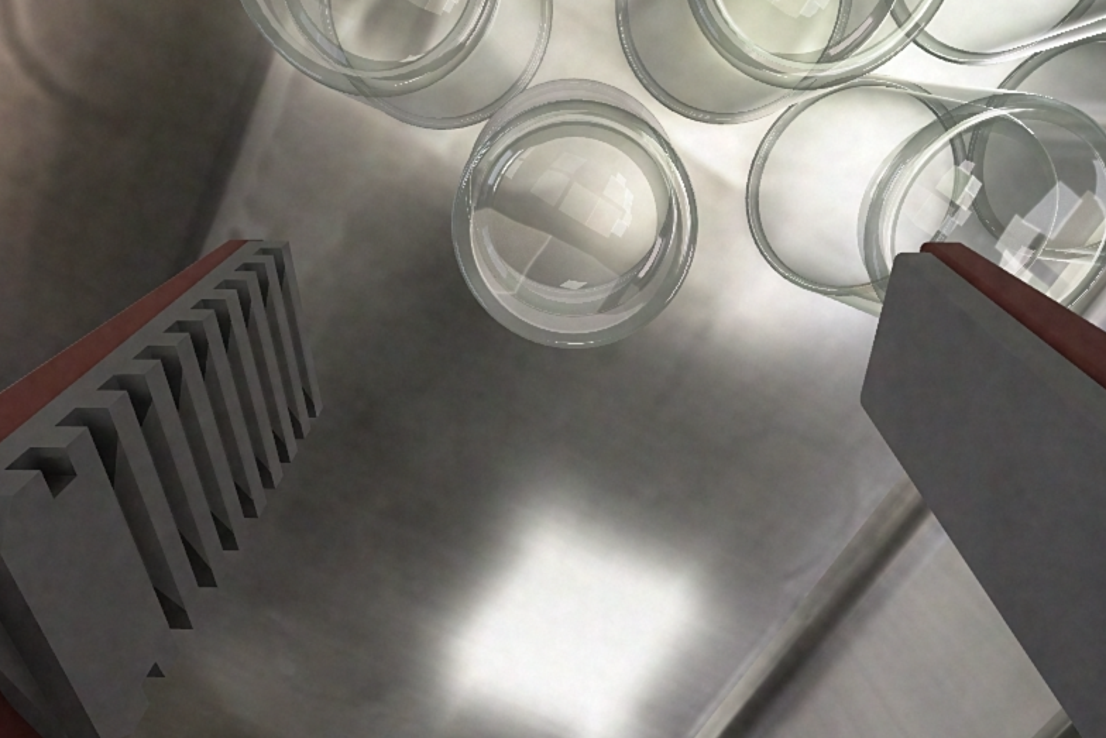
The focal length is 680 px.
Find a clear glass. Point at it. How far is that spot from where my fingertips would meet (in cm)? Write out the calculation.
Where the fingertips would meet: at (589, 327), depth ~ 7.3 cm
Clear glass: at (546, 195), depth ~ 10.9 cm
Forward = object depth - fingertip depth = 10.9 - 7.3 = 3.6 cm
Right of the fingertips ~ -0.5 cm
Down from the fingertips ~ -2.2 cm
Straight-line distance = sqrt(forward**2 + right**2 + down**2) = sqrt(3.6**2 + (-0.5)**2 + (-2.2)**2) = 4.2 cm
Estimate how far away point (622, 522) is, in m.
0.197
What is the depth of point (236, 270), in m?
0.062
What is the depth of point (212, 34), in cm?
15.6
